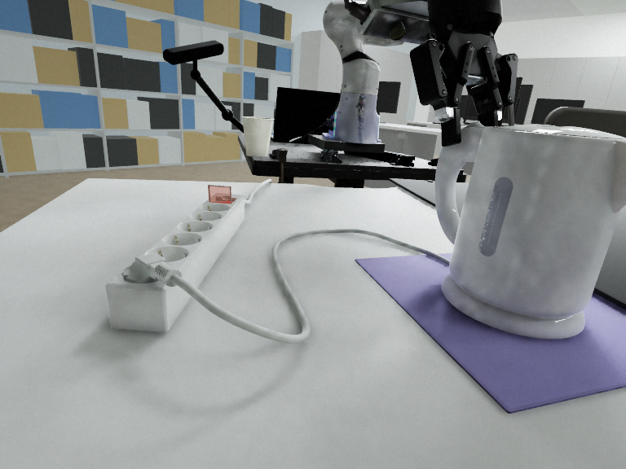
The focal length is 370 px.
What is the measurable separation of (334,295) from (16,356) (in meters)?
0.266

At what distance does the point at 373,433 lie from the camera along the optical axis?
22.8 cm

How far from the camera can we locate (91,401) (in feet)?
0.771

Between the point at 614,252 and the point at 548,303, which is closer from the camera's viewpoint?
the point at 548,303

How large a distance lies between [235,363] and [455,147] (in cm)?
32.2

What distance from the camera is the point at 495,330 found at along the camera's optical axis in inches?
13.56

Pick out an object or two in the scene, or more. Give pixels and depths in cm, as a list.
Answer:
- white paper cup (254, 142): 103.7 cm
- purple mat (595, 363): 30.7 cm
- white kettle (503, 258): 33.0 cm
- kettle power cord (283, 281): 39.6 cm

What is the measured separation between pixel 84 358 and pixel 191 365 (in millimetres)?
78

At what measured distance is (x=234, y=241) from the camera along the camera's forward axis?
0.513 metres

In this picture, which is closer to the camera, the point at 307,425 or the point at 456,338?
the point at 307,425

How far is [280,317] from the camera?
0.341m

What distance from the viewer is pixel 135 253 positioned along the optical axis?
1.477 feet

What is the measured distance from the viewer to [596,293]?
42.6 centimetres

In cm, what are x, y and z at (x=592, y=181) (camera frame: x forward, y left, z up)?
(29.2, -21.9, 4.1)

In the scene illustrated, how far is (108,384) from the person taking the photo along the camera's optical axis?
0.249 metres

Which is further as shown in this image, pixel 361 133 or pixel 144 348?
pixel 361 133

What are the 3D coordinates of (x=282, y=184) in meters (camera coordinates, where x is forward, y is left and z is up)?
(0.884, 0.073, 0.119)

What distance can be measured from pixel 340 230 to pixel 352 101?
0.654m
